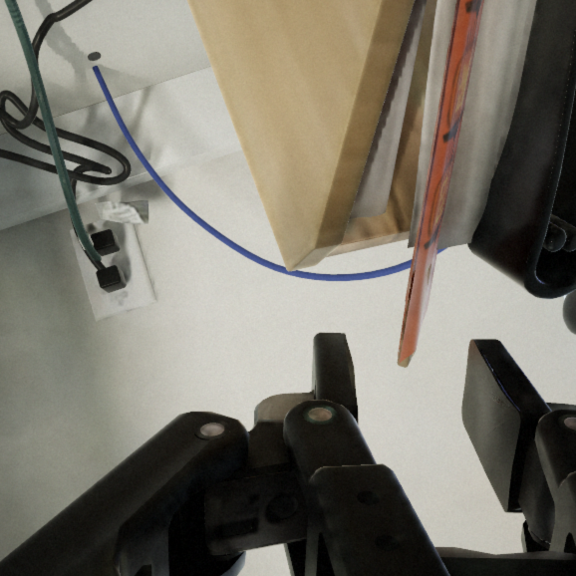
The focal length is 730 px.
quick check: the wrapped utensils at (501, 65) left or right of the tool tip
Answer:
Right.
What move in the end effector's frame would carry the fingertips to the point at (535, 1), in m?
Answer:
0.031 metres to the right, 0.084 metres up and 0.026 metres forward.
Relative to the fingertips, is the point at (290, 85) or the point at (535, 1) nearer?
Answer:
The point at (290, 85).
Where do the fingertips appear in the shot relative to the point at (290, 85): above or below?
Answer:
Below.
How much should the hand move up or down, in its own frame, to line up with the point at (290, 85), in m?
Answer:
0.065 metres up.
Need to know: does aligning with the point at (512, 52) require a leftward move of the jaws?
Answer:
No.
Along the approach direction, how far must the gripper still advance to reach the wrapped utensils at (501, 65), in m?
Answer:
0.021 metres.
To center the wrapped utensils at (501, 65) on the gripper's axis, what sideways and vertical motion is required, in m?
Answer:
0.023 metres to the right and 0.070 metres up.
